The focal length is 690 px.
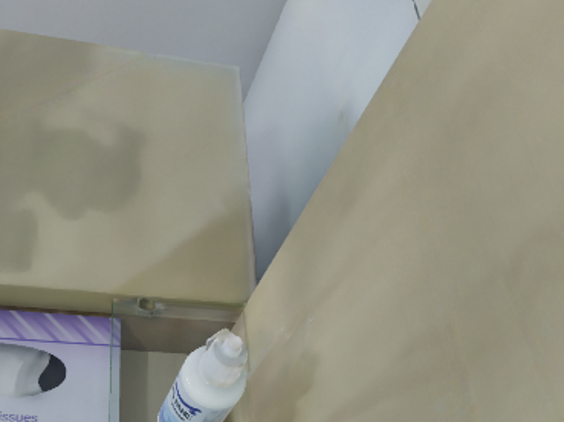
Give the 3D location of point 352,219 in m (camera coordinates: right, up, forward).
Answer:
(0.042, -0.005, 0.427)

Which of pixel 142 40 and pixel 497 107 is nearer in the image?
pixel 497 107

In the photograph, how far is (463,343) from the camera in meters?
0.307

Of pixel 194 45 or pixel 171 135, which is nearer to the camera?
pixel 171 135

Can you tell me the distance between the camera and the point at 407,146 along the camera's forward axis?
376 mm

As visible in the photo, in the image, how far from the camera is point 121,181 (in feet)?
2.086

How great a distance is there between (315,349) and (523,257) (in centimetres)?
20.0

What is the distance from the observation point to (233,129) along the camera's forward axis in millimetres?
727

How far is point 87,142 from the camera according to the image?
2.133 ft

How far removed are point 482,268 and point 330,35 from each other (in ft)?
2.361

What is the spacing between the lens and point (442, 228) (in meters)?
0.335

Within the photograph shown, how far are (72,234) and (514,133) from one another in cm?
40.1

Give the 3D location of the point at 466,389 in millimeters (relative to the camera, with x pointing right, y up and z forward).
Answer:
(77, -75, 301)

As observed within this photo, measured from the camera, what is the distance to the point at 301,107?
104.1 cm

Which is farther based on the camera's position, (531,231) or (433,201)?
(433,201)

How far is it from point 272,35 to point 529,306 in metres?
1.042

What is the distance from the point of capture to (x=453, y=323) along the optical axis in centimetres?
31.6

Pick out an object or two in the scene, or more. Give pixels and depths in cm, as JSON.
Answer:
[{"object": "white solution bottle", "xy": [197, 412], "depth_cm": 45.1}]
